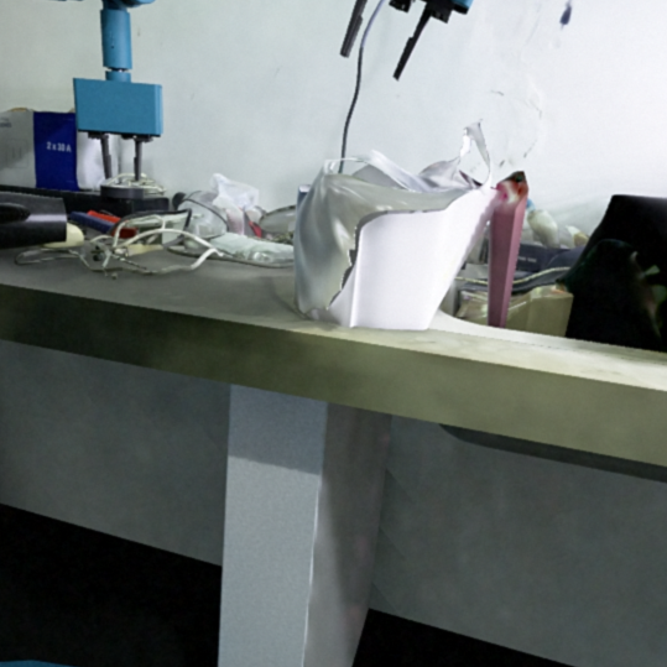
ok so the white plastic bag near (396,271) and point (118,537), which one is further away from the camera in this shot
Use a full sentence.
When the white plastic bag near (396,271) and point (118,537) are compared by camera distance, the farther is point (118,537).
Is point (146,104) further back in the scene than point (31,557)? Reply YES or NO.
NO
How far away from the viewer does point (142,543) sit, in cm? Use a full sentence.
The camera depth at point (142,543) is 144.2 centimeters.
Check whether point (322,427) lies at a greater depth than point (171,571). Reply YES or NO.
NO
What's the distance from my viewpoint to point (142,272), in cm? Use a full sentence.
The photo places point (142,272) at a depth of 64.8 centimeters.
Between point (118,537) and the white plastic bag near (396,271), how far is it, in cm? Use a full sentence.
The segment joining the white plastic bag near (396,271) and point (118,537) has a length of 126.7 centimeters.
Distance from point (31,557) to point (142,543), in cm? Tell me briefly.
Straight-line distance, point (142,543) to point (31,557): 25.4 centimeters.
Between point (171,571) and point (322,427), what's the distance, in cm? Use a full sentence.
In the real scene, point (171,571) and point (322,427) are separated by 98.3 centimeters, point to point.
